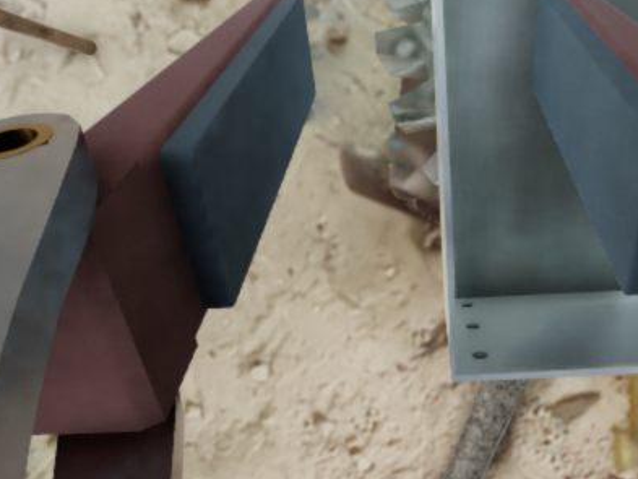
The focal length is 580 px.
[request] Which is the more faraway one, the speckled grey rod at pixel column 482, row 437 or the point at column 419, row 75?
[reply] The farther one is the speckled grey rod at pixel column 482, row 437.
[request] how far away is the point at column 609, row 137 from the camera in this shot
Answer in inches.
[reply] Depth: 2 inches.
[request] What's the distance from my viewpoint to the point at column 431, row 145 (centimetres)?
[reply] Roughly 27 centimetres.
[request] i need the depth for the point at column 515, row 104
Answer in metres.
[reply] Maybe 0.13 metres.
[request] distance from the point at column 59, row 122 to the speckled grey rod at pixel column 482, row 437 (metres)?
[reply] My estimate is 0.29 metres.
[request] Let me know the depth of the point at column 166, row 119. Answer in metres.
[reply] The point at column 166, row 119 sits about 0.06 metres away.
